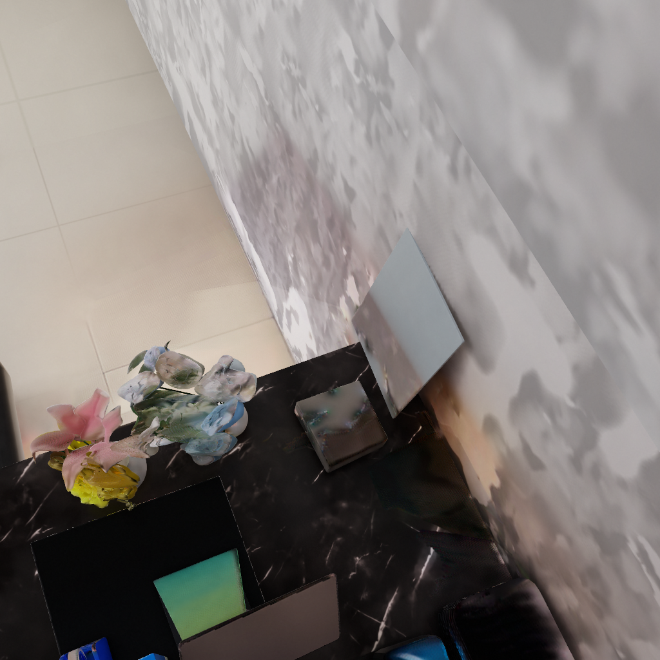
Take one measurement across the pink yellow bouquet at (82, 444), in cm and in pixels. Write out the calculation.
Physical size: about 18.1 cm
Edge pixels: (63, 403), (109, 501)
Size in pixels = sqrt((109 - 63)^2 + (501 - 403)^2) = 108 px
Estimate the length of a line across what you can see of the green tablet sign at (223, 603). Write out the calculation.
Physical size: about 26.9 cm
Edge pixels: (161, 603), (338, 603)
Size in pixels = 338 - 161 = 177 px
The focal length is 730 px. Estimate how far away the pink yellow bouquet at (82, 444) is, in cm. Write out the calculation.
Distance = focal length * physical size / size in pixels = 730 * 18.1 / 108 = 122.3 cm
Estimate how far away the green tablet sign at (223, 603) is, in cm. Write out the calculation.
Distance = focal length * physical size / size in pixels = 730 * 26.9 / 177 = 110.9 cm
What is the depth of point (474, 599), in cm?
122.6
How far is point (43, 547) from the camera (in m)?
1.192
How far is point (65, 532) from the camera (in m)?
1.206
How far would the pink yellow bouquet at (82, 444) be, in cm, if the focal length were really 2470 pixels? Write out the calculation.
Distance = focal length * physical size / size in pixels = 2470 * 18.1 / 108 = 414.0 cm
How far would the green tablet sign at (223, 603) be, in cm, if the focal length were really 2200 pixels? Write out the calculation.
Distance = focal length * physical size / size in pixels = 2200 * 26.9 / 177 = 334.4 cm
